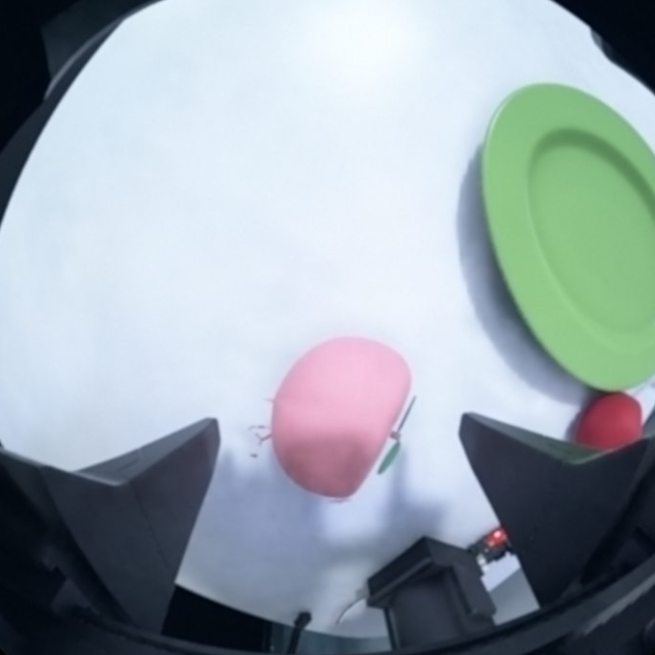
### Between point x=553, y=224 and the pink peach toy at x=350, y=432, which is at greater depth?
Point x=553, y=224

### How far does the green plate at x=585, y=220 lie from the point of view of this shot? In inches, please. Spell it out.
Five inches

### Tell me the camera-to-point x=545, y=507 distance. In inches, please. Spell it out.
Two inches

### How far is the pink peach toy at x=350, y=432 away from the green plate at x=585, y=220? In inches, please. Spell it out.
Seven inches

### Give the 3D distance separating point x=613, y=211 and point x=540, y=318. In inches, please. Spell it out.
Four inches

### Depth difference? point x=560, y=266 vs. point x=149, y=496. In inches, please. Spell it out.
Three inches

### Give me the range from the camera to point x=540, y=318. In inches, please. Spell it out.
Five inches

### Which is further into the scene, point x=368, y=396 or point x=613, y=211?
Point x=613, y=211

